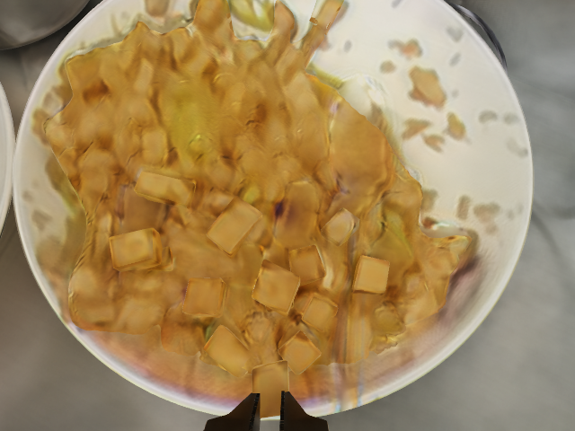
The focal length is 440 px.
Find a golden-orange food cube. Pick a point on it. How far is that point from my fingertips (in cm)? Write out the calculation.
Where the fingertips would meet: at (271, 394), depth ≈ 15.8 cm
Golden-orange food cube: at (269, 378), depth ≈ 15.0 cm
Forward = object depth − fingertip depth = 15.0 − 15.8 = -0.8 cm
Right of the fingertips ≈ -0.1 cm
Down from the fingertips ≈ -0.9 cm
Straight-line distance = √(forward² + right² + down²) = √((-0.8)² + (-0.1)² + (-0.9)²) = 1.2 cm
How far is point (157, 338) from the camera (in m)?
0.203
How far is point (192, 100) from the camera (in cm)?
23.5
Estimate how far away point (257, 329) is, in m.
0.208
